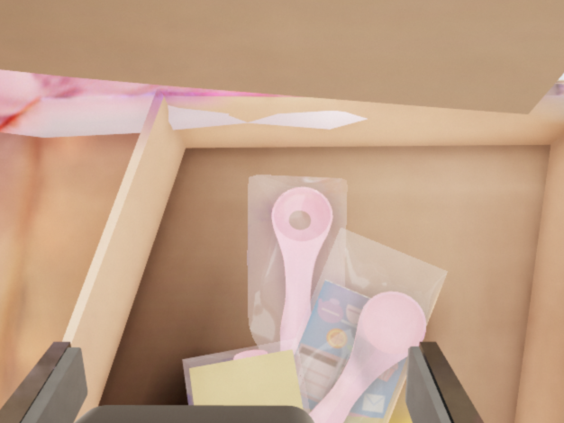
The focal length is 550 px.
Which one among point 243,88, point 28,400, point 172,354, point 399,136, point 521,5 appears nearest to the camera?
point 28,400

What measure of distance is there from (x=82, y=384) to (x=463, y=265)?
262mm

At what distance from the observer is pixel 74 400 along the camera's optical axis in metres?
0.129

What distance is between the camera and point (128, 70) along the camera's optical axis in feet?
0.804

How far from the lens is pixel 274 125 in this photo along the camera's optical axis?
32.6cm

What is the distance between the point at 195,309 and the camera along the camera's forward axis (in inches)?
12.99

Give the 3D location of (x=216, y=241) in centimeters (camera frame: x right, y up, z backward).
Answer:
(-4.1, -1.9, -34.3)

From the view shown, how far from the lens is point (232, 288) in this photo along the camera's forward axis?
13.17 inches

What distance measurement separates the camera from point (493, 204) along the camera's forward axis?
35.2cm

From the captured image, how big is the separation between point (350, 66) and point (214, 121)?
4.12 inches

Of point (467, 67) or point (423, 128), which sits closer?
point (467, 67)

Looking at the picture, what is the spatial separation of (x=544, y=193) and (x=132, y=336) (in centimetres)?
27.2

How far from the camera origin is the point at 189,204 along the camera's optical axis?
1.147ft

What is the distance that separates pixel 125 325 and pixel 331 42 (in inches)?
8.08

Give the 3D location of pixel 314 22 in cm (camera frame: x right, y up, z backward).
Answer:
(1.2, 6.9, -20.3)

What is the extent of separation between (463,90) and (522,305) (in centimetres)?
15.0

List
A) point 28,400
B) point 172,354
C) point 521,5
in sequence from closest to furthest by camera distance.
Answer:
point 28,400, point 521,5, point 172,354

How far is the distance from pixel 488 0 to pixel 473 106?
0.296 ft

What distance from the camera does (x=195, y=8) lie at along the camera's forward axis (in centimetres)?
19.4

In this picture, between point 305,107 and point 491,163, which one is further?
point 491,163

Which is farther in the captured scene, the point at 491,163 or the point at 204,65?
the point at 491,163

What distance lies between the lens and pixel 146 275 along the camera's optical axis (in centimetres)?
33.5

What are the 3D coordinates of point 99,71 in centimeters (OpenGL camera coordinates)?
(-8.1, 6.2, -24.7)
